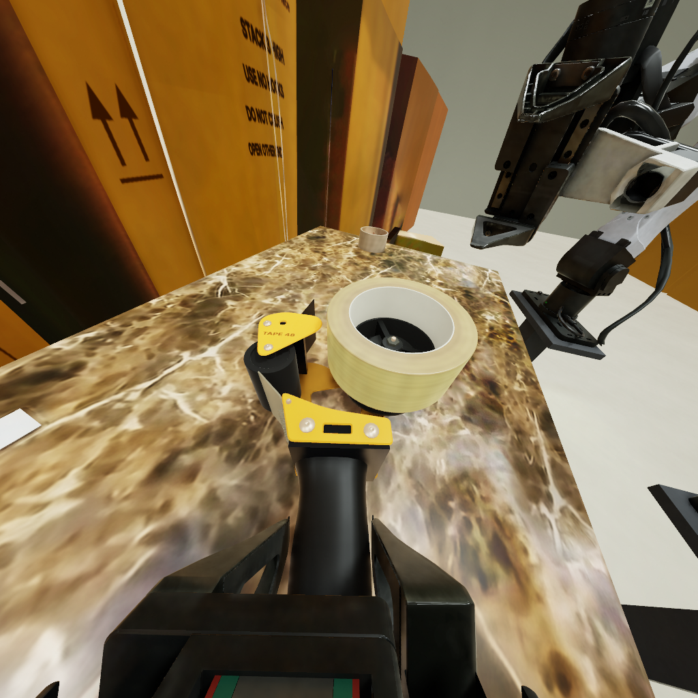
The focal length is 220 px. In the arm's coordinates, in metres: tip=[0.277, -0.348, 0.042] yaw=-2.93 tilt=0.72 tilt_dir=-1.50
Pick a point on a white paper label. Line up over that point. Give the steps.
White paper label: at (11, 433)
Spot straight below the gripper: (325, 541)
Error right in the picture ≈ -0.277 m
Error up in the picture ≈ 0.066 m
Picture right, in the arm's axes = (cos(yaw), sin(yaw)) = (cos(-2.93), sin(-2.93)) = (-0.978, -0.210)
Picture up, in the arm's axes = (-sin(yaw), cos(yaw)) = (0.210, -0.978)
Move = error right × picture right + error up × picture up = -0.277 × (-0.978, -0.210) + 0.066 × (0.210, -0.978) = (0.285, -0.006) m
New position = tip + move = (0.277, -0.348) + (0.285, -0.006) = (0.562, -0.354) m
Length of the move = √(0.285² + (-0.006)²) = 0.285 m
Lined up already (within 0.02 m)? 0.285 ≥ 0.02, so no
